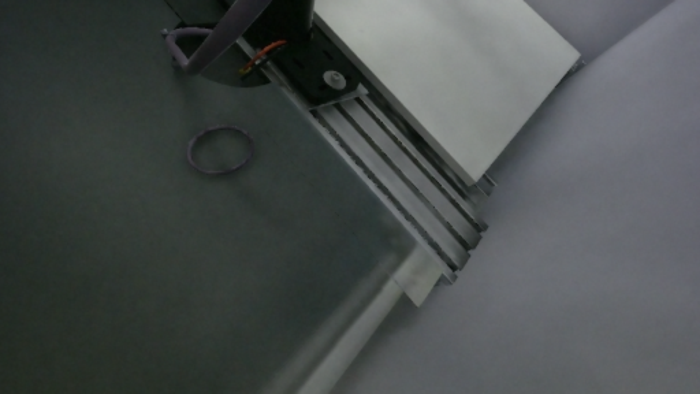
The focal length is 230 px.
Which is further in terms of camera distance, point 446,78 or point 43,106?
point 446,78

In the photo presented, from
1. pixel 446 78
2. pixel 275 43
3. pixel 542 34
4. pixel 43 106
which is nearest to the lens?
pixel 43 106

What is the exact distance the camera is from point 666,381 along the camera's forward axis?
0.072 meters

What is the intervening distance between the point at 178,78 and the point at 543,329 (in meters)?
0.307

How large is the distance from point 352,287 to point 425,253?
77 millimetres

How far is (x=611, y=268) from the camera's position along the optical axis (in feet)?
0.374

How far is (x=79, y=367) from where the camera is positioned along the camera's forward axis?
114 mm

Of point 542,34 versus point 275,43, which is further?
point 542,34

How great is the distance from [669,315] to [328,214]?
17.6 centimetres

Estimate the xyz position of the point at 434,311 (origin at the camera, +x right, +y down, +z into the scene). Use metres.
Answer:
(0.072, 0.098, 0.195)

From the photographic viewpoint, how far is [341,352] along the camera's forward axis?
15.4cm

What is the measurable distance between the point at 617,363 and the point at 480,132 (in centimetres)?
28.8

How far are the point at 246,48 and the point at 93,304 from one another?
9.62 inches

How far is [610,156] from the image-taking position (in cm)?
19.4

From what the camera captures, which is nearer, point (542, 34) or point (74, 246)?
point (74, 246)

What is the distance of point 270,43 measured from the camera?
0.224m

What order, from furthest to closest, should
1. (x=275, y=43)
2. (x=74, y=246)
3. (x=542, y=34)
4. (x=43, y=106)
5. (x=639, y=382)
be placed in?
(x=542, y=34)
(x=275, y=43)
(x=43, y=106)
(x=74, y=246)
(x=639, y=382)

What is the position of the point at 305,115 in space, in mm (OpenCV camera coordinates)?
(-45, -82, 228)

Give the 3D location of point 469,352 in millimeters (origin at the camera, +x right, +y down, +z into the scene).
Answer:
(71, 92, 135)

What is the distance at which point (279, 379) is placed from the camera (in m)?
0.138

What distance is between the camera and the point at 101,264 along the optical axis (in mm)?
132

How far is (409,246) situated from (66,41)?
320mm

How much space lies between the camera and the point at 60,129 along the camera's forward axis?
152mm
